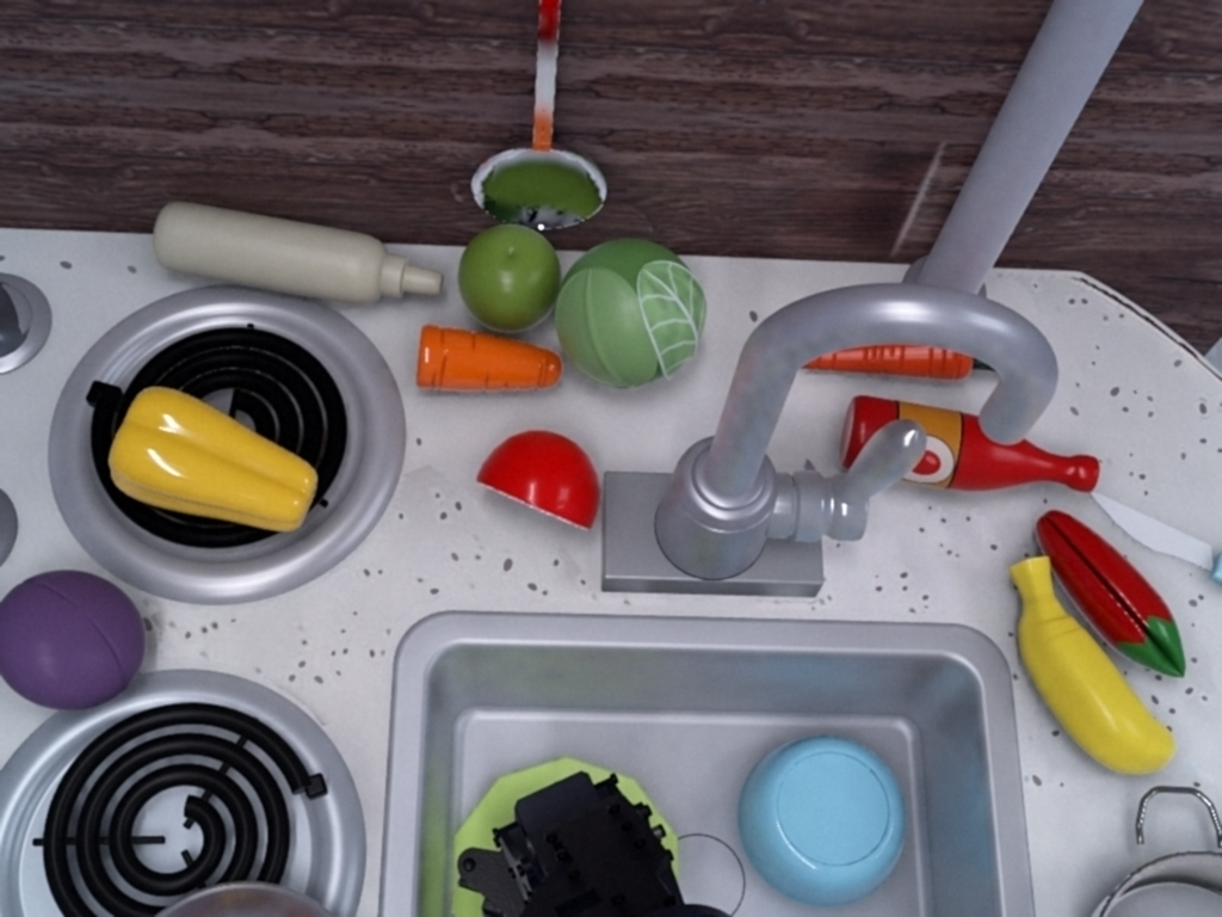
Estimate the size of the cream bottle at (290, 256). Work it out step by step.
Real size ≈ 12.8 cm
Opposite edges: (154, 232), (442, 284)
Apparent size = √((442 − 154)² + (284 − 232)²) = 293 px
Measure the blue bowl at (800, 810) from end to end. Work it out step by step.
Real size ≈ 7.4 cm
Opposite edges: (822, 735), (822, 907)
Apparent size = 907 − 735 = 172 px
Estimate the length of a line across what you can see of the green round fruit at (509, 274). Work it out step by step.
Real size ≈ 4.8 cm
Opposite edges: (494, 330), (523, 225)
Apparent size = √((523 − 494)² + (330 − 225)²) = 109 px
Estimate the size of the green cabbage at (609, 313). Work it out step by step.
Real size ≈ 6.5 cm
Opposite edges: (555, 313), (706, 313)
Apparent size = 706 − 555 = 151 px
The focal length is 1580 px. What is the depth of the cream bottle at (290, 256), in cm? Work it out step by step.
Distance = focal length × real size ÷ apparent size = 1580 × 12.8 ÷ 293 = 69.0 cm
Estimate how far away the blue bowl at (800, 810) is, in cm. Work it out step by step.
Distance = focal length × real size ÷ apparent size = 1580 × 7.4 ÷ 172 = 68.0 cm
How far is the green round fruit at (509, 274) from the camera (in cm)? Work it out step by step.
Distance = focal length × real size ÷ apparent size = 1580 × 4.8 ÷ 109 = 69.6 cm
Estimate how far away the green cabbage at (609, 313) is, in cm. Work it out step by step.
Distance = focal length × real size ÷ apparent size = 1580 × 6.5 ÷ 151 = 68.0 cm
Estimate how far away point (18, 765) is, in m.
0.623
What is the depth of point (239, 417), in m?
0.695
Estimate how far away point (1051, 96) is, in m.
0.584
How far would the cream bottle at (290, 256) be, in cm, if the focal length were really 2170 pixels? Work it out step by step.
Distance = focal length × real size ÷ apparent size = 2170 × 12.8 ÷ 293 = 94.8 cm
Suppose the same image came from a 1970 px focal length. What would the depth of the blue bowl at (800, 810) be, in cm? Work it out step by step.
Distance = focal length × real size ÷ apparent size = 1970 × 7.4 ÷ 172 = 84.8 cm
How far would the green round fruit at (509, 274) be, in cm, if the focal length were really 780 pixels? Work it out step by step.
Distance = focal length × real size ÷ apparent size = 780 × 4.8 ÷ 109 = 34.3 cm
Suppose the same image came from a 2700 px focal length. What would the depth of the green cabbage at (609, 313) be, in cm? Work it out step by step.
Distance = focal length × real size ÷ apparent size = 2700 × 6.5 ÷ 151 = 116.2 cm
